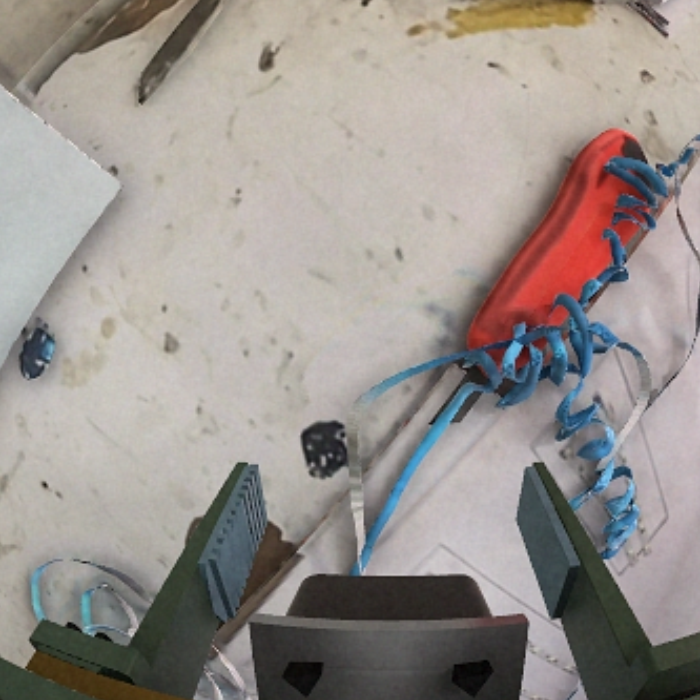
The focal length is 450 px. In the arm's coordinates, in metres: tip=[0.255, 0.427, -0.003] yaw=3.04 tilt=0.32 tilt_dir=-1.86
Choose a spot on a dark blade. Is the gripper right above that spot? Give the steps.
Dark blade: pixel (186, 30)
Going straight down, the gripper lands at: (380, 443)
Gap right in the picture ≈ -0.117 m
Gap up in the picture ≈ 0.233 m
Picture right, in the arm's axes = (cos(yaw), sin(yaw)) = (cos(3.04), sin(3.04)) = (-0.995, 0.101)
Picture up, in the arm's axes = (-sin(yaw), cos(yaw)) = (-0.101, -0.995)
Move = gap right × picture right + gap up × picture up = -0.117 × (-0.995, 0.101) + 0.233 × (-0.101, -0.995) = (0.093, -0.244) m
Goal = tip + move = (0.255, 0.427) + (0.093, -0.244) = (0.348, 0.183) m
Distance to move = √(0.093² + (-0.244)²) = 0.261 m
Lined up (within 0.02 m)? 0.261 ≥ 0.02, so no
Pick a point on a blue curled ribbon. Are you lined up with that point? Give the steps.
Blue curled ribbon: pixel (579, 419)
Going straight down, the gripper lands at: (380, 443)
Gap right in the picture ≈ 0.100 m
Gap up in the picture ≈ 0.010 m
Picture right, in the arm's axes = (cos(yaw), sin(yaw)) = (cos(3.04), sin(3.04)) = (-0.995, 0.101)
Picture up, in the arm's axes = (-sin(yaw), cos(yaw)) = (-0.101, -0.995)
Move = gap right × picture right + gap up × picture up = 0.100 × (-0.995, 0.101) + 0.010 × (-0.101, -0.995) = (-0.101, 0.000) m
Goal = tip + move = (0.255, 0.427) + (-0.101, 0.000) = (0.154, 0.427) m
Distance to move = √((-0.101)² + 0.000²) = 0.101 m
Lined up (within 0.02 m)? 0.101 ≥ 0.02, so no
